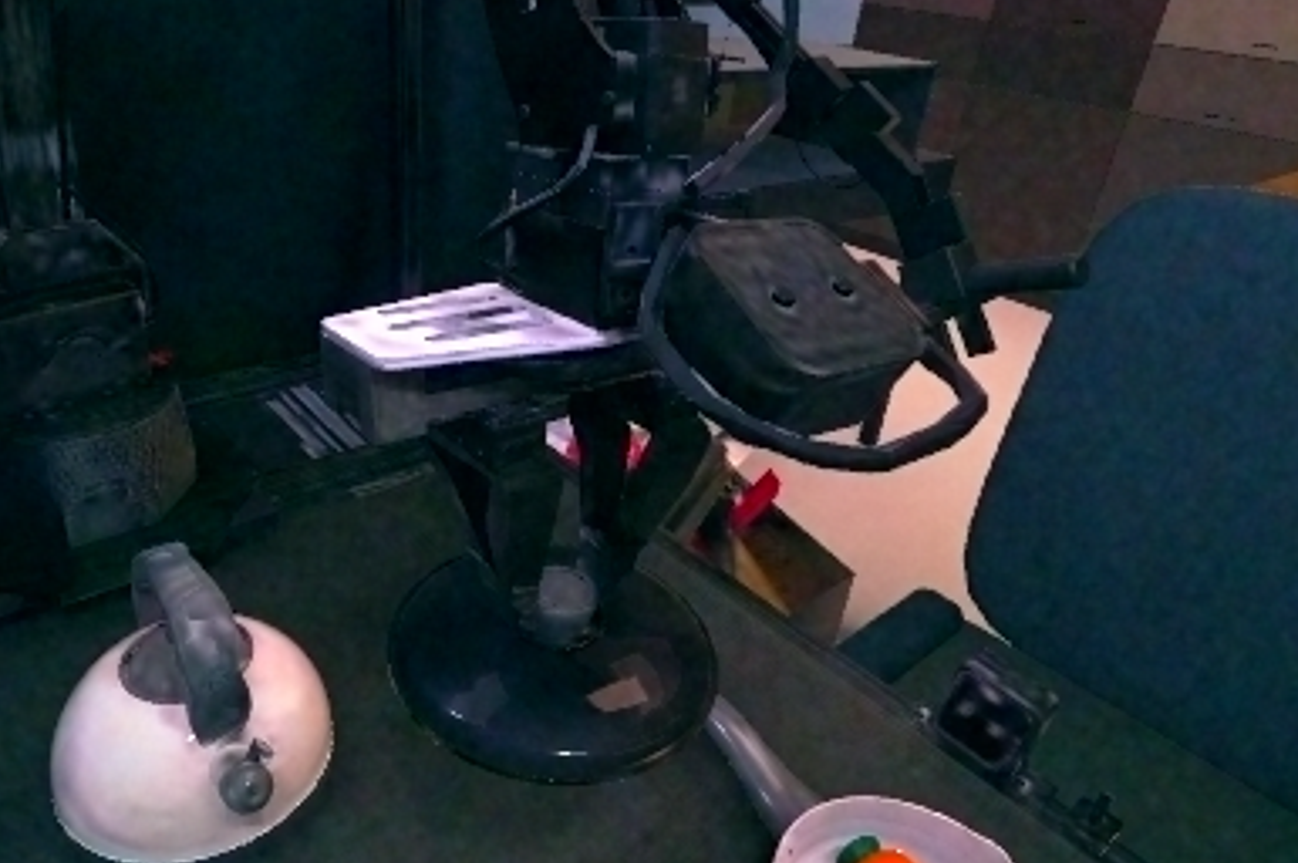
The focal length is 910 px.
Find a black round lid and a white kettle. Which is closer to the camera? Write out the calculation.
Black round lid: at (642, 689), depth ≈ 30.6 cm
White kettle: at (241, 736), depth ≈ 39.7 cm
Comparison: 30.6 < 39.7
Closer to the camera: black round lid
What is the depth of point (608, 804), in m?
0.452
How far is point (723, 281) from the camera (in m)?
0.193
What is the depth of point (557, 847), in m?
0.428
